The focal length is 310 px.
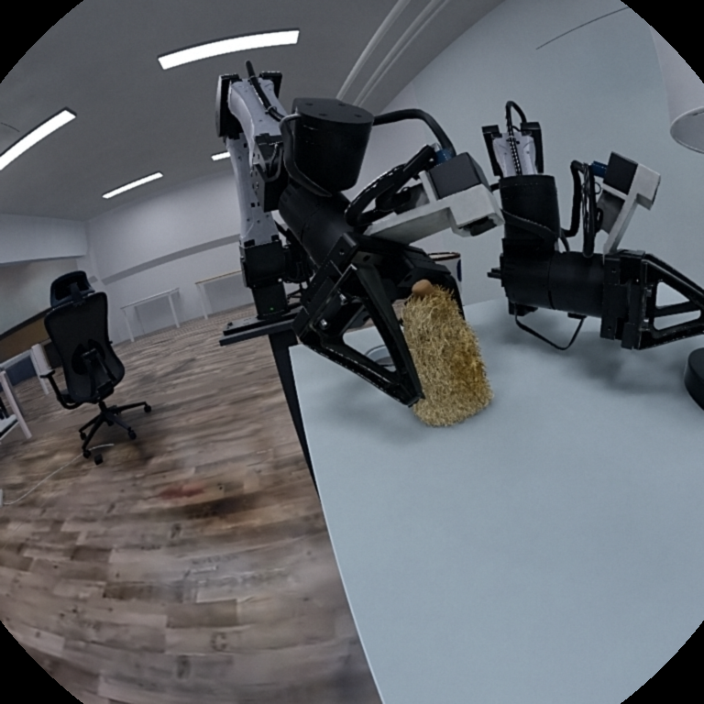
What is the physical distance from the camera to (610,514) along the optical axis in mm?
95

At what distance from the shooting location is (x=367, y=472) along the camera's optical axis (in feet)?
0.562

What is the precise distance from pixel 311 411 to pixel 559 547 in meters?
0.204

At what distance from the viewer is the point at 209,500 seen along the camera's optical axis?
3.739ft

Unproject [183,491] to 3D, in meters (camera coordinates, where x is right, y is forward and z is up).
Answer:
(-0.800, 1.194, -0.665)

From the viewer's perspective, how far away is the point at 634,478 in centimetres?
10.6

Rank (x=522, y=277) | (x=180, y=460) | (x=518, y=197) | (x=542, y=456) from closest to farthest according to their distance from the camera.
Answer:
(x=542, y=456) → (x=518, y=197) → (x=522, y=277) → (x=180, y=460)

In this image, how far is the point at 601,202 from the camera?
170mm

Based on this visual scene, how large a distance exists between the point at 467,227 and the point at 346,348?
0.357 ft

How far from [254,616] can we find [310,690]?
296mm

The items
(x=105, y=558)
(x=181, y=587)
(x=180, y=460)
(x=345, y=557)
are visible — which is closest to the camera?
(x=345, y=557)

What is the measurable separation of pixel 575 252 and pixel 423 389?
0.186m

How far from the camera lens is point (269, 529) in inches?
38.37

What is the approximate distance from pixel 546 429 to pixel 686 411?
0.131 m

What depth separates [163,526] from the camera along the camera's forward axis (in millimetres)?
982

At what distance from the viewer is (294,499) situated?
1.115 metres

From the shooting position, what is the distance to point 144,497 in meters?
1.153

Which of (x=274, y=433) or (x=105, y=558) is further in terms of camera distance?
(x=274, y=433)

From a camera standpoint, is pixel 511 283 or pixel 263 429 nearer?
pixel 511 283

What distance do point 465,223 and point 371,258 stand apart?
65mm

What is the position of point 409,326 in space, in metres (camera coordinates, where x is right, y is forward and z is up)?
(0.035, 0.185, 0.016)

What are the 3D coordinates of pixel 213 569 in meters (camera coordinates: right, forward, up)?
(-0.485, 0.798, -0.760)

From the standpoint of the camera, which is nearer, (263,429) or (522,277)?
(522,277)
